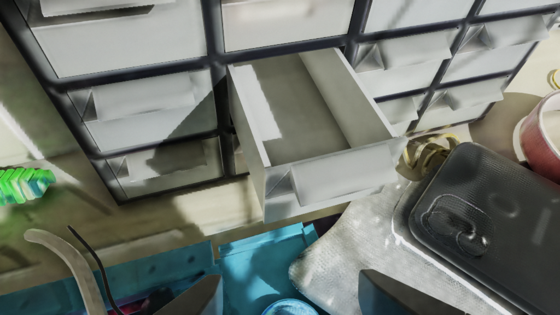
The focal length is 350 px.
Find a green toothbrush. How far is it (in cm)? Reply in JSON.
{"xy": [14, 180], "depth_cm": 15.6}
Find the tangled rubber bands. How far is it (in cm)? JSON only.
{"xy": [439, 151], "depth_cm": 19.0}
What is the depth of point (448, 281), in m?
0.15
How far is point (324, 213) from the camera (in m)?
0.17
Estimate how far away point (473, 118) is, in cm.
21.2
